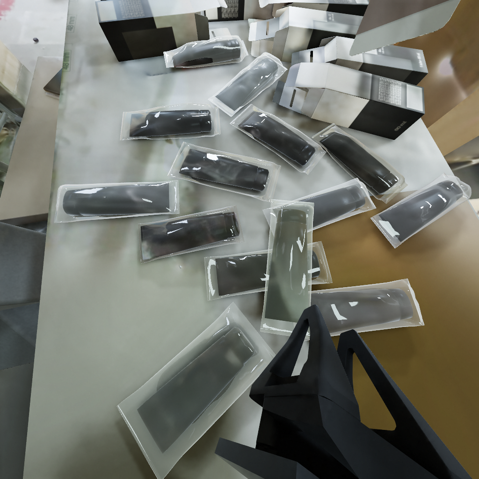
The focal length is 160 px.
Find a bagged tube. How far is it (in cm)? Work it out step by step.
Position in the image: (287, 293)
Endpoints: (283, 335), (294, 201)
Size in pixels = √((294 - 283)² + (335 - 201)²) = 134 px
True size ≈ 16.1 cm
Distance from the camera = focal length × true size / size in pixels = 160 × 16.1 / 134 = 19.2 cm
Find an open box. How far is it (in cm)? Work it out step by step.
Position in the image: (395, 104)
Endpoints: (285, 81), (421, 116)
Size in pixels = √((421 - 285)² + (116 - 81)²) = 140 px
True size ≈ 22.9 cm
Distance from the camera = focal length × true size / size in pixels = 160 × 22.9 / 140 = 26.2 cm
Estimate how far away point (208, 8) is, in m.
0.29
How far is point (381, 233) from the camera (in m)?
0.25
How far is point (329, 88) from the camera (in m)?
0.26
